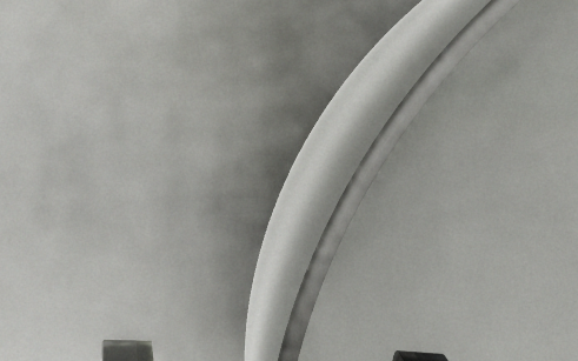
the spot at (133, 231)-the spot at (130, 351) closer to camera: the spot at (130, 351)
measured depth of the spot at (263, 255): 7.2 in
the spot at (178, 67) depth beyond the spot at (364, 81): 1.3 in
